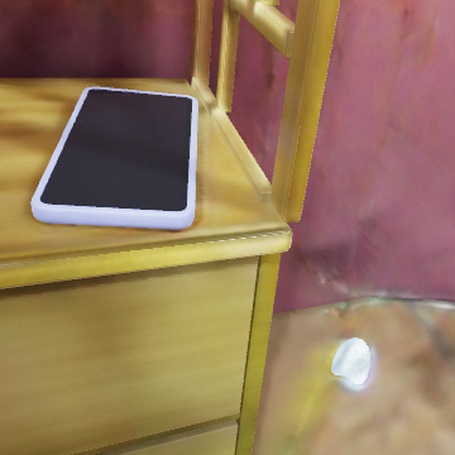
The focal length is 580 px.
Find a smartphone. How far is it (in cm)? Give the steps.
Location: (143, 151)
Edges: (53, 154), (195, 161)
Size in the image = sqrt((195 - 53)^2 + (161 - 154)^2) = 142 px
Physical size ≈ 8.5 cm
Depth = focal length * physical size / size in the image = 580 * 8.5 / 142 = 34.7 cm
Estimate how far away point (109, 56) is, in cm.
52.9
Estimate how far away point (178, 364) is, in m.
0.38
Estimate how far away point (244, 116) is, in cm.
61.7
